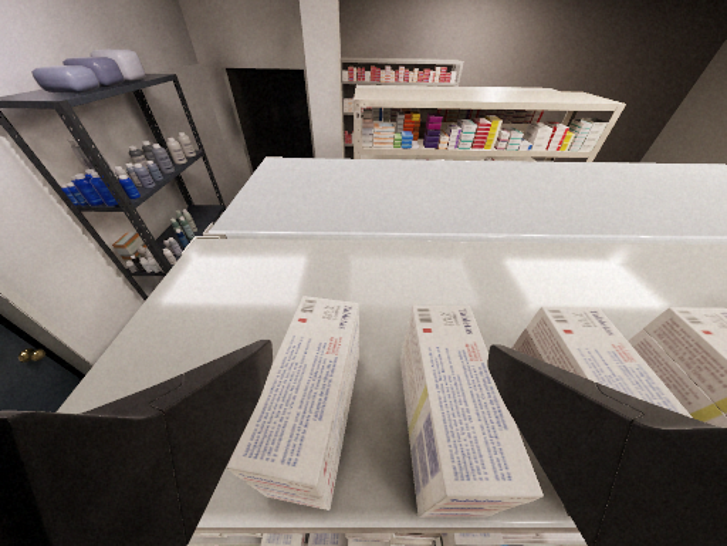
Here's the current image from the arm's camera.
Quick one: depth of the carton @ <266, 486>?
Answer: approx. 0.140 m
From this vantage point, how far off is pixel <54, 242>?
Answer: approx. 1.309 m
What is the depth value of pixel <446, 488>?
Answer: approx. 0.116 m
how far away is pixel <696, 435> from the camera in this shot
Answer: approx. 0.045 m
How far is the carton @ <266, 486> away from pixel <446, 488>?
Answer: approx. 0.093 m
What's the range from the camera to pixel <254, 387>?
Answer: approx. 0.090 m
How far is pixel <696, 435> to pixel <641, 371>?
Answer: approx. 0.159 m
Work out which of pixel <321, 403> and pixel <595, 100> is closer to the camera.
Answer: pixel <321, 403>
